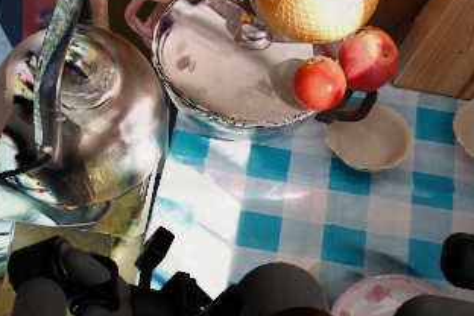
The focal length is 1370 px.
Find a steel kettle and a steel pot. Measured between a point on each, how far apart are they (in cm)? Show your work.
Steel kettle: at (132, 131), depth ≈ 173.3 cm
Steel pot: at (233, 132), depth ≈ 179.0 cm
Offset across the image ≈ 13.0 cm
Depth offset = 179.0 - 173.3 = 5.7 cm
Straight-line distance = √(offset across the image² + depth offset²) = √(13.0² + 5.7²) = 14.2 cm
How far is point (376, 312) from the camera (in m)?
1.664
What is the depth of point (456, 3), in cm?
177.2
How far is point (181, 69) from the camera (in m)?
1.795
